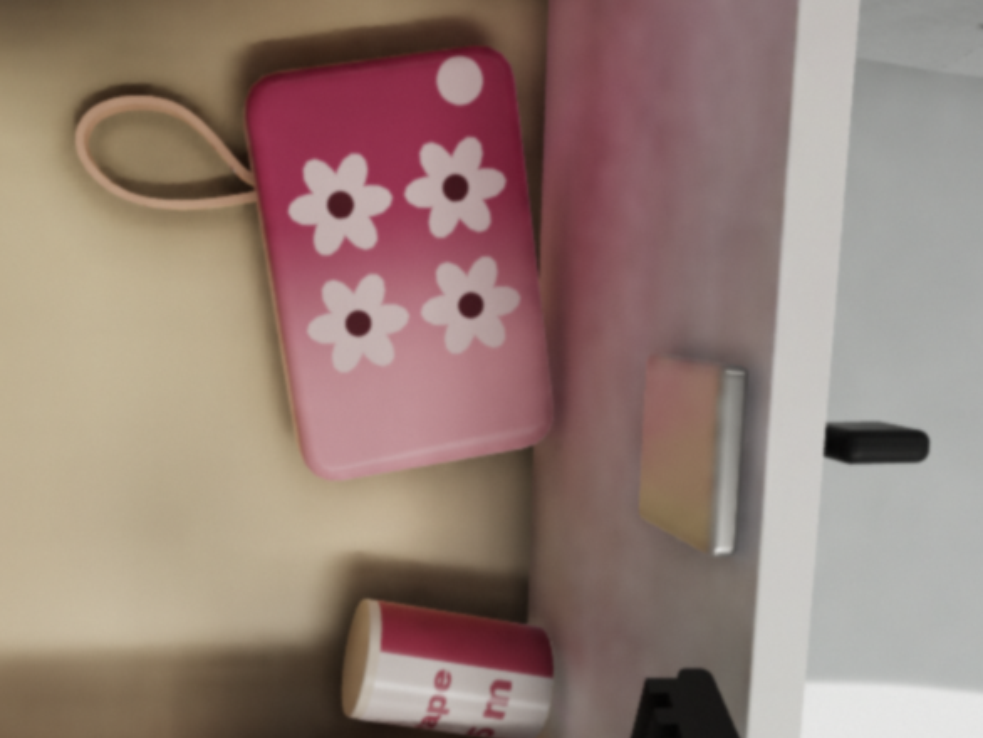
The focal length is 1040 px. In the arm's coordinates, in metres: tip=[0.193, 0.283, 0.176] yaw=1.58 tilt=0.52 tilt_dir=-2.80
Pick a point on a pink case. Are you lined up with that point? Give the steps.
Pink case: pixel (411, 343)
Spot straight below the gripper: (456, 435)
Gap right in the image ~ -0.015 m
Gap up in the image ~ 0.030 m
Image right, in the arm's axes = (cos(yaw), sin(yaw)) = (cos(1.58), sin(1.58)) = (-0.009, 1.000)
Image up, in the arm's axes = (-sin(yaw), cos(yaw)) = (-1.000, -0.009)
Move = gap right * image right + gap up * image up = -0.015 * (-0.009, 1.000) + 0.030 * (-1.000, -0.009) = (-0.030, -0.015) m
Goal = tip + move = (0.193, 0.283) + (-0.030, -0.015) = (0.163, 0.268) m
Length of the move = sqrt((-0.030)**2 + (-0.015)**2) = 0.034 m
Lined up (within 0.02 m)? 0.034 >= 0.02, so no
